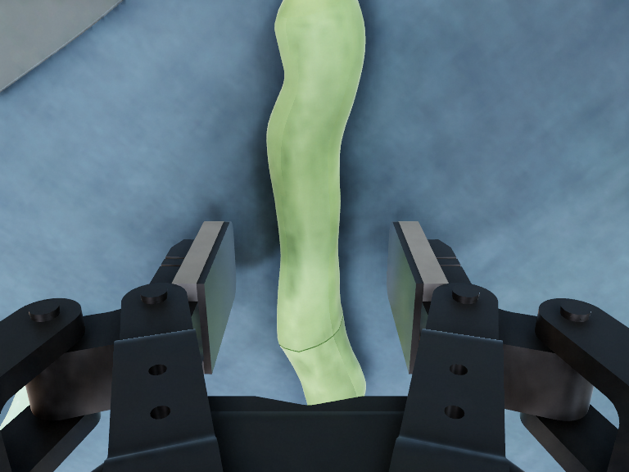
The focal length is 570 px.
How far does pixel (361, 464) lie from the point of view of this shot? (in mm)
Close to 71 millimeters.
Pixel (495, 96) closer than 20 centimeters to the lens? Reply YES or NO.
YES
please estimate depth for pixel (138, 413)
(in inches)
Somewhere near 2.8 inches.
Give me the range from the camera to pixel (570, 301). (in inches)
It's 4.1 inches away.
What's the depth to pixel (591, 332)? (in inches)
Roughly 3.8 inches.
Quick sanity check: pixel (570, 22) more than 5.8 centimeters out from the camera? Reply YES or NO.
YES
